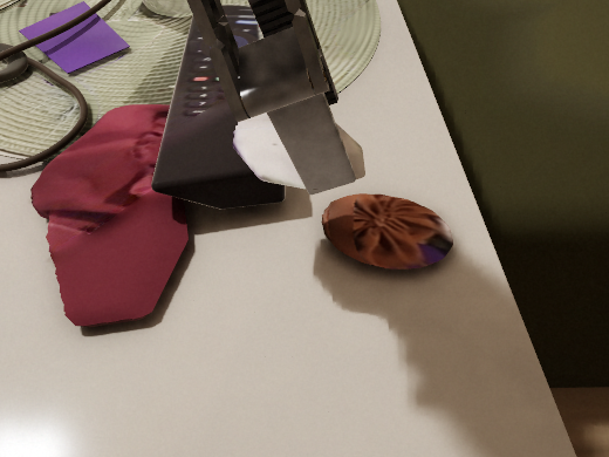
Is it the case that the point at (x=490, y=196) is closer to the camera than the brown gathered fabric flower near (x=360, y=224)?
No
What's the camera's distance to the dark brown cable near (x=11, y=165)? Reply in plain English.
It's about 0.350m away.
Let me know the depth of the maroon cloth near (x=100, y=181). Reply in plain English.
Maybe 0.332m.
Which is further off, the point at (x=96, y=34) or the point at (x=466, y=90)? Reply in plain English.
The point at (x=466, y=90) is the more distant one.
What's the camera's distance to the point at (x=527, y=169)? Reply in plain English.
Estimated at 0.723m.
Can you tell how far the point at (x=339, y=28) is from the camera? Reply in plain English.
The depth is 0.471m.
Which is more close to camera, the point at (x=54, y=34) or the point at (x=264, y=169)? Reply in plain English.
The point at (x=264, y=169) is closer to the camera.
